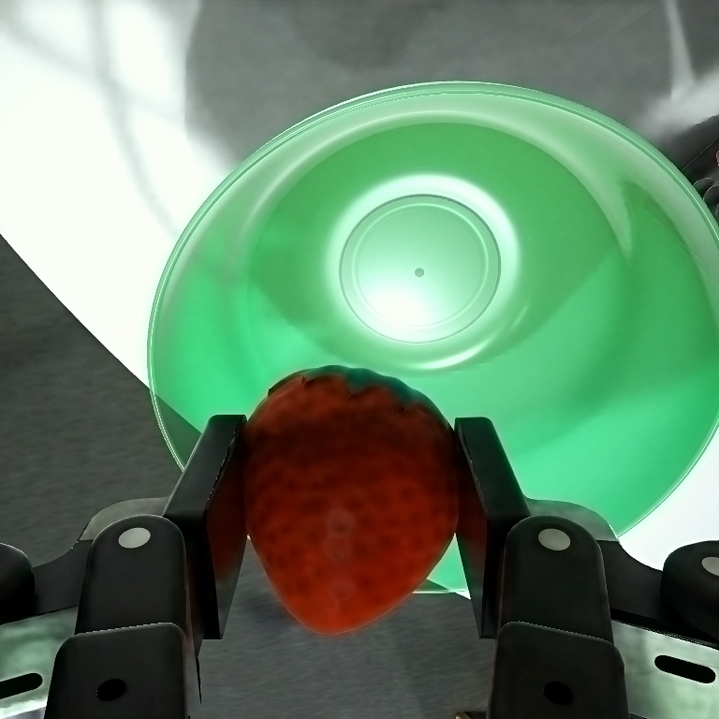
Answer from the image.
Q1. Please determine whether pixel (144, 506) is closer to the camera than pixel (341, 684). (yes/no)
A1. Yes

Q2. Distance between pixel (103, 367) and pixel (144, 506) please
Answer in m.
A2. 1.117

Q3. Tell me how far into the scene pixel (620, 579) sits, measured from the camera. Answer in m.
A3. 0.089

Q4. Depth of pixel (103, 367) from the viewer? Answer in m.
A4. 1.148

